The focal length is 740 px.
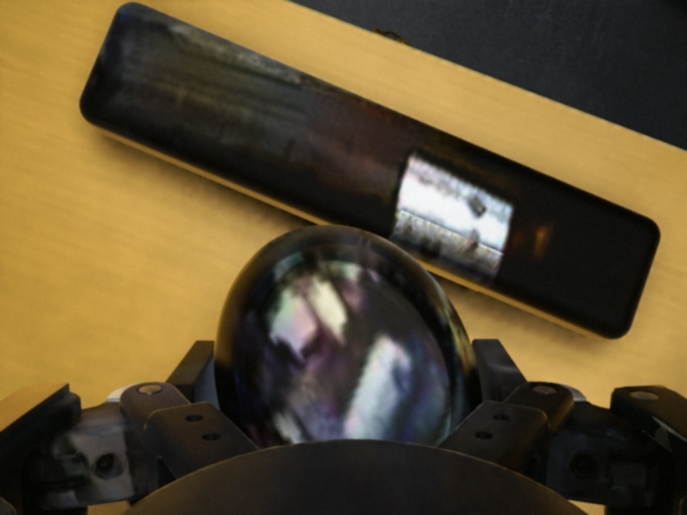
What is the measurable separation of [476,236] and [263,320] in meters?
0.10

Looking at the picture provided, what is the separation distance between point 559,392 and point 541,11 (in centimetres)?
100.4

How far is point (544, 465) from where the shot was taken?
13.0 cm

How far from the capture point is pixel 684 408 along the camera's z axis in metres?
0.14

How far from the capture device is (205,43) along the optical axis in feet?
0.79

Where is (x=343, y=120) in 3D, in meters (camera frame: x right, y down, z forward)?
(0.000, -0.045, 0.242)

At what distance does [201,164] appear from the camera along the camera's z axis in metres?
0.24

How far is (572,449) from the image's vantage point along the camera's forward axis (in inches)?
5.72

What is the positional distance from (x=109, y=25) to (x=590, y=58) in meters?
0.91

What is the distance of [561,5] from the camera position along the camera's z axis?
1049 millimetres

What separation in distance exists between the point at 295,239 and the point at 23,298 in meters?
0.14

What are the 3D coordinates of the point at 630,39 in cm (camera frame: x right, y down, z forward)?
(41.1, -31.1, 105.1)

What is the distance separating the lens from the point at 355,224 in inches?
9.53

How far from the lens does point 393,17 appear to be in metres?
1.03

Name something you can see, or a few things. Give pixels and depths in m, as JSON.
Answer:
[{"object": "long black box", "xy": [232, 135], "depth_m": 0.240}]

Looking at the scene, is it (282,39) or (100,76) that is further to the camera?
(282,39)

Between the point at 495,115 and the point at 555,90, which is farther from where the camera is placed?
the point at 555,90

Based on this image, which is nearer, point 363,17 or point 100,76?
point 100,76
